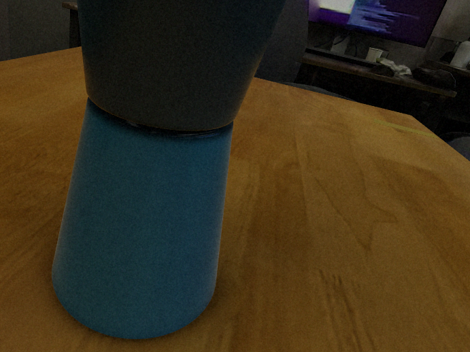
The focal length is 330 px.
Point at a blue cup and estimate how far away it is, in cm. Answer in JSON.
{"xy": [169, 249], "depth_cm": 11.5}
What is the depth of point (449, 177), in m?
0.347
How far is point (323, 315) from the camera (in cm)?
15.3
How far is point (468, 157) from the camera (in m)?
1.100
